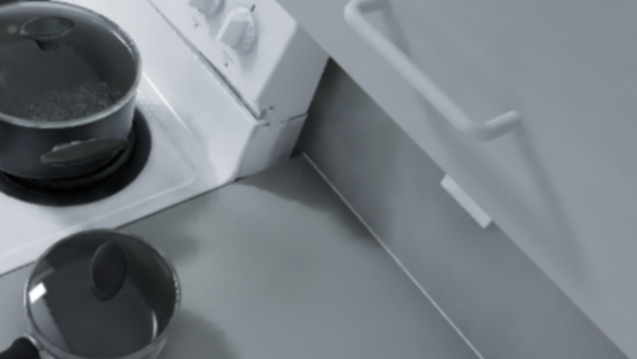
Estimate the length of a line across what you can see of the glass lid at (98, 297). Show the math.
Actual size ≈ 15.2 cm
Opposite edges: (23, 297), (180, 297)
Size in pixels = 180 - 23 = 157 px
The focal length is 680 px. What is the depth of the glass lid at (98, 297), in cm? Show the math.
Distance = focal length · actual size / size in pixels = 680 · 15.2 / 157 = 65.8 cm
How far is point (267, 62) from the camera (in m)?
0.797
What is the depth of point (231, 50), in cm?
83.7
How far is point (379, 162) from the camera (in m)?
0.880
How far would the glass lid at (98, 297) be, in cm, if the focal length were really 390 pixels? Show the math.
Distance = focal length · actual size / size in pixels = 390 · 15.2 / 157 = 37.8 cm
